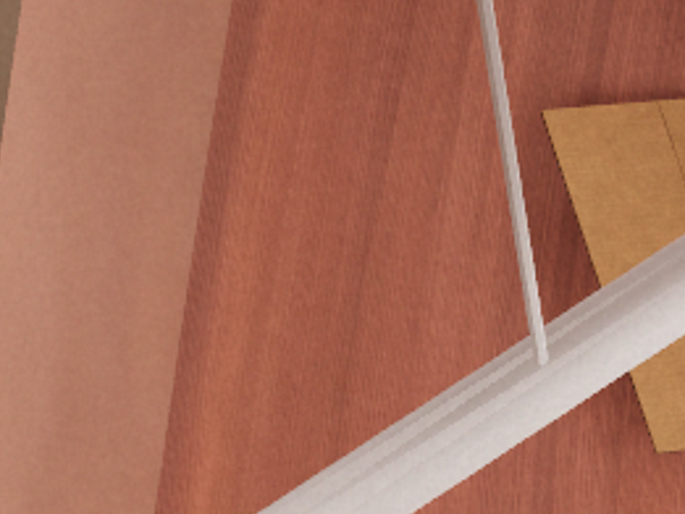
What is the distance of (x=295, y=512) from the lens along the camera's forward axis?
2742 mm

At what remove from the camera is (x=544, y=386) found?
2.759 metres

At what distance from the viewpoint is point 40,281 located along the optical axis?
12.818 ft

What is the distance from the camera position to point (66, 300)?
4007 mm

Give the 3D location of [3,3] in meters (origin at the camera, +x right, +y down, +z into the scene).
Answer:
(-0.277, -0.208, 5.496)

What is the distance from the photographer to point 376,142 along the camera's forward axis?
4526 mm

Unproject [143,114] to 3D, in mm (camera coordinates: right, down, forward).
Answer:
(-126, -91, 4243)

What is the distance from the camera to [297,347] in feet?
14.654

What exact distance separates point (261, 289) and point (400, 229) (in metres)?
0.102

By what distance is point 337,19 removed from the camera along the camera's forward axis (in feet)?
14.990

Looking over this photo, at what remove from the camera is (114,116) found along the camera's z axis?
13.556 ft

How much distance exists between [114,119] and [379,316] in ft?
1.301

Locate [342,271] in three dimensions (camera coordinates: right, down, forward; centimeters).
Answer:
(0.0, 1.0, 448.8)

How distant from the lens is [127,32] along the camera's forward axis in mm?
4155
